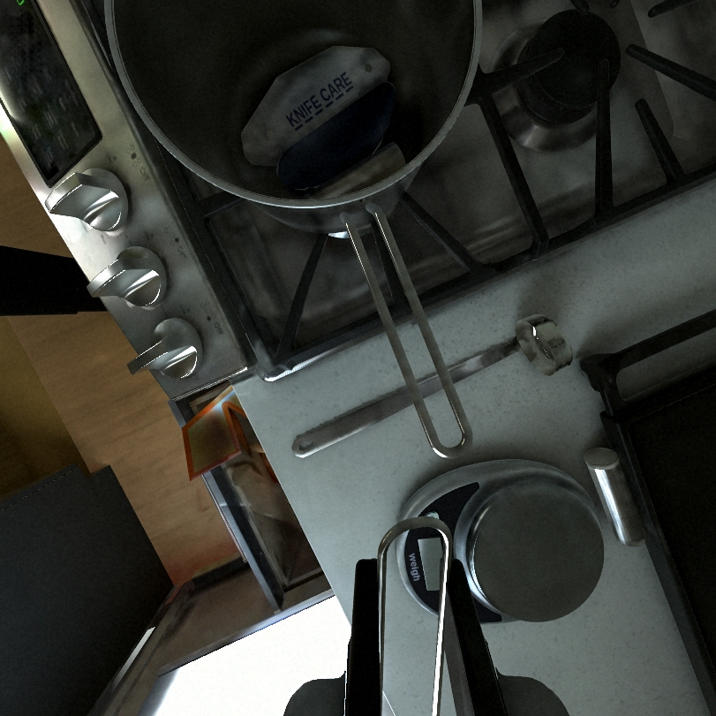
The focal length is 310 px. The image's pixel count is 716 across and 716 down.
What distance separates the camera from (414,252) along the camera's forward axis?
31.3 centimetres

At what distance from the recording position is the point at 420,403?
0.15 metres

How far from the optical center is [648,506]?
29.4 cm

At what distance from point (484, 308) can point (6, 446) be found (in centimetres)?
180.6

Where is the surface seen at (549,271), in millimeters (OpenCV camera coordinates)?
(191, -90, 288)

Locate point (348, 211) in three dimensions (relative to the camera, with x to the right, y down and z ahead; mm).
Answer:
(-5, -87, 172)

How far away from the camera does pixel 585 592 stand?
307 mm

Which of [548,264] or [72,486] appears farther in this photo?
[72,486]

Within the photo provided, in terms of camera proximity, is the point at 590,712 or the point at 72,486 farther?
the point at 72,486

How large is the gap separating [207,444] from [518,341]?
31.77 inches

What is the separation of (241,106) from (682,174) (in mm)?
366

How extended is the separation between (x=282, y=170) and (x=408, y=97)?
0.11 meters

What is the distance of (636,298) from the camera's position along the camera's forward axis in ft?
0.95

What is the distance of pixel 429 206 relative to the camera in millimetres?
304

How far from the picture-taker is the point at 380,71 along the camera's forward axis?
0.20m

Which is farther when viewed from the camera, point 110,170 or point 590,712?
point 590,712

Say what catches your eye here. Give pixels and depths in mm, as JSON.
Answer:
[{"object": "long metal utensil", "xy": [553, 345], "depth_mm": 244}, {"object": "knife sharpener", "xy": [329, 96], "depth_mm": 204}, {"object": "range knob", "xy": [136, 284], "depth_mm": 273}]

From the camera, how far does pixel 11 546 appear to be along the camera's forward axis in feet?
3.22
